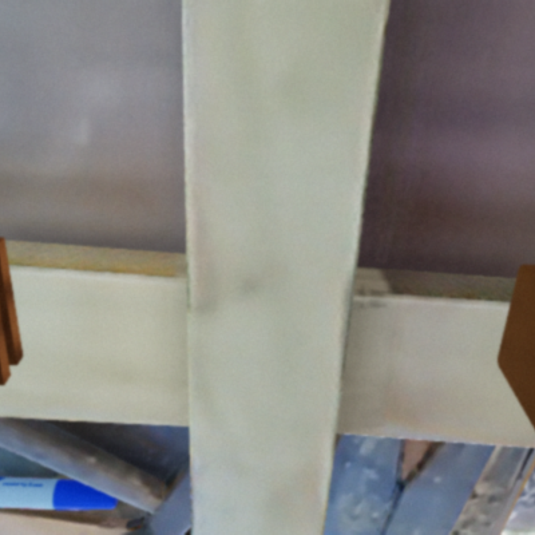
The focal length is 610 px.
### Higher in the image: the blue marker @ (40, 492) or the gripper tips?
The gripper tips

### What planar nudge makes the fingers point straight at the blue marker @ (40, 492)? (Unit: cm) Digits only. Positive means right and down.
(-15.0, +26.6)

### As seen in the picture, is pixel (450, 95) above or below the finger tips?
Above

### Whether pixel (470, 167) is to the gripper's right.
Yes

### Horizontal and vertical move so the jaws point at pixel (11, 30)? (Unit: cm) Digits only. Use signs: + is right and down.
(-6.0, -2.4)

